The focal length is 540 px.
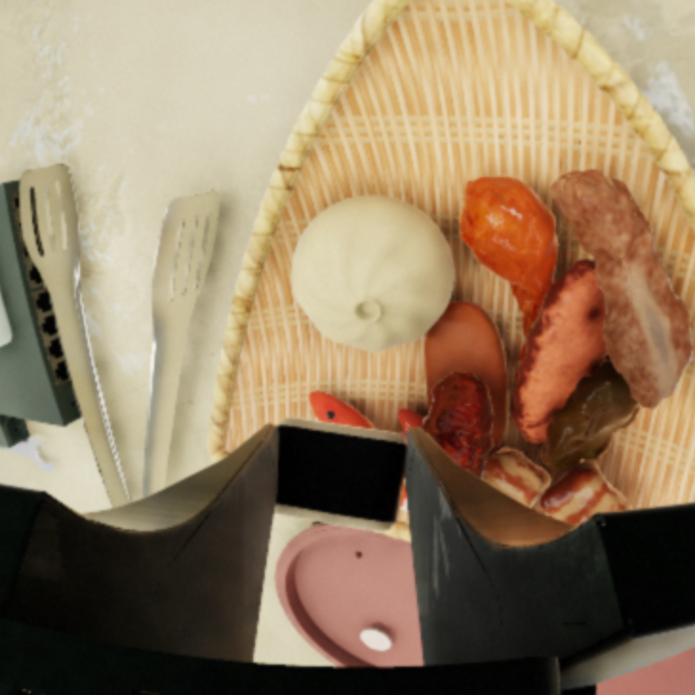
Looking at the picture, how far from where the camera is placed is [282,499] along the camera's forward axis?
0.481 feet

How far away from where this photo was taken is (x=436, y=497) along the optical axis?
0.101 metres

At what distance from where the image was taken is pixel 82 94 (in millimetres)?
248

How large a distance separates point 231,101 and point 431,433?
0.164 meters

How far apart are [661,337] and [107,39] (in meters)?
0.287

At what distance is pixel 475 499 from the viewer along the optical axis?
90 millimetres

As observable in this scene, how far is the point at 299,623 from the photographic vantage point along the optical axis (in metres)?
0.301

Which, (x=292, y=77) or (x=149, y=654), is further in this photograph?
(x=292, y=77)

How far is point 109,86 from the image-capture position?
239mm

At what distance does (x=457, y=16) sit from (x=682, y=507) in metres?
0.136

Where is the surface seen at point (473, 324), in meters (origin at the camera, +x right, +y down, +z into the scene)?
(0.045, -0.008, 0.190)

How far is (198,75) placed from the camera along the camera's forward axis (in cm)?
21.7

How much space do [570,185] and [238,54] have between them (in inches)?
6.08

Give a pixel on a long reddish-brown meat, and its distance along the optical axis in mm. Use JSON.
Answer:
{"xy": [646, 360], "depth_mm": 139}

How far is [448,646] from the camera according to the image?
87 mm

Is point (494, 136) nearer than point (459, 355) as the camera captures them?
Yes

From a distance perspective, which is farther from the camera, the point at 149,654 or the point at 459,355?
the point at 459,355

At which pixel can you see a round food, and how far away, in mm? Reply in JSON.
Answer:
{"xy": [376, 273], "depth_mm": 165}

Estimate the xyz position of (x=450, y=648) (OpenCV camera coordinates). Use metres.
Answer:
(0.018, 0.055, 0.086)
